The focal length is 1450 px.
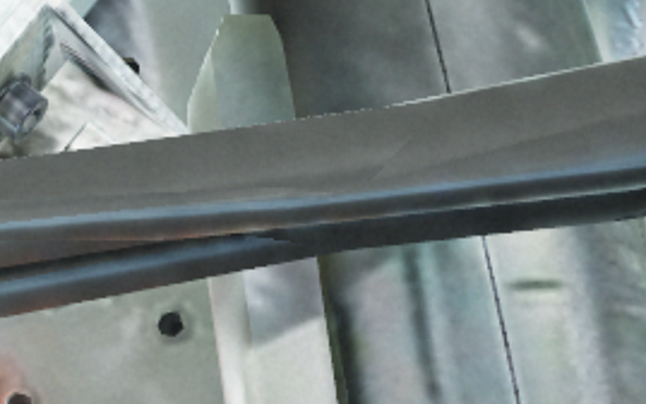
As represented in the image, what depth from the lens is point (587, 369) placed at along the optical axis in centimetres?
16.8

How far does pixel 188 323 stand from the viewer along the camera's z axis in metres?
0.30

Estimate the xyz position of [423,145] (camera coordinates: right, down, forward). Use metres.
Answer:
(0.003, -0.002, 0.046)

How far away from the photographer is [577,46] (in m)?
0.19

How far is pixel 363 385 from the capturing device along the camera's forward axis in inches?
6.68

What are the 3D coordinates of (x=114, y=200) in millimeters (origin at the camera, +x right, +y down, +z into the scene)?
(-7, 0, 47)

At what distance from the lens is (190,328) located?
11.79 inches

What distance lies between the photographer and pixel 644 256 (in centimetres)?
18.1

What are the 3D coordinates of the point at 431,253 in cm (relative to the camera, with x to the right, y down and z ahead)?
(1.3, 0.6, 17.3)

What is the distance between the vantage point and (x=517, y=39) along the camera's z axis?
0.618 feet

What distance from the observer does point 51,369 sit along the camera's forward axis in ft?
0.97

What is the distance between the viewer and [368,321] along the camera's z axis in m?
0.17
